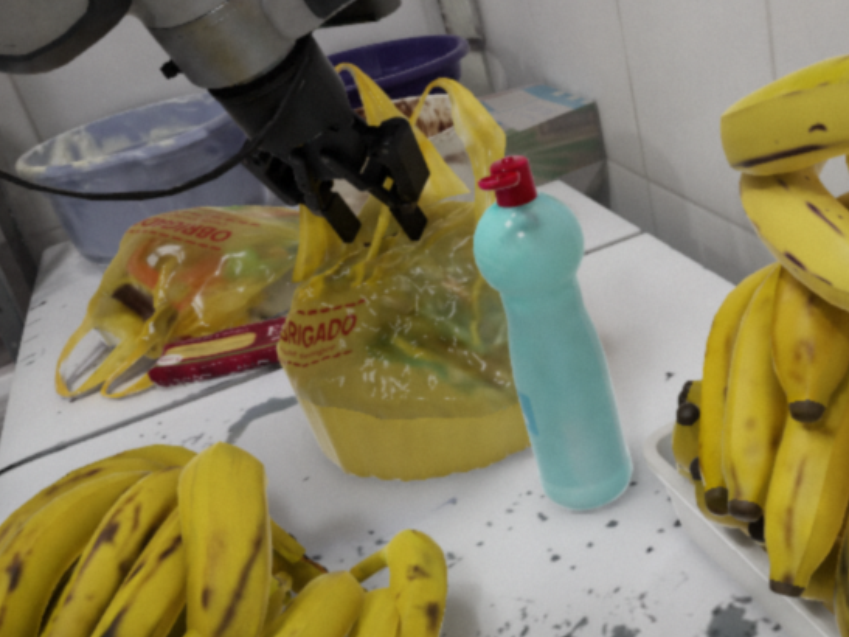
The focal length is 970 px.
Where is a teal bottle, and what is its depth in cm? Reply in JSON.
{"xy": [589, 457], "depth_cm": 61.1}
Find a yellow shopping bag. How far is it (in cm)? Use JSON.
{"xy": [180, 252], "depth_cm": 101.2}
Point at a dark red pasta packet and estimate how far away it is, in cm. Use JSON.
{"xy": [232, 345], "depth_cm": 93.8}
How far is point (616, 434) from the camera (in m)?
0.621
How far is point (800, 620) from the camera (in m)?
0.478
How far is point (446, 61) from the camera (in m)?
1.278
